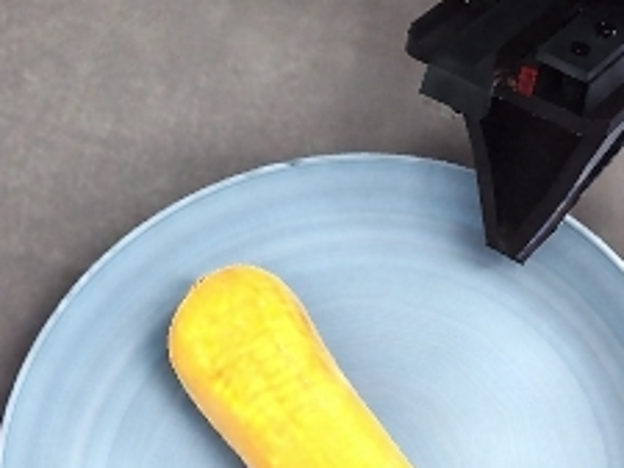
Estimate the true distance between the point at (395, 162) and the point at (400, 433). Answer in meters. Tell me briefly. The 3D distance between the point at (395, 162) and the point at (400, 433) comes to 0.080 m.
Depth to the point at (506, 422), please. Answer in meters. Tell me briefly. Looking through the camera, the point at (506, 422) is about 0.702 m away.
Guess how far the point at (203, 419) is from the lens. Answer in meters. Tell me briefly. The point at (203, 419) appears at a camera distance of 0.714 m.
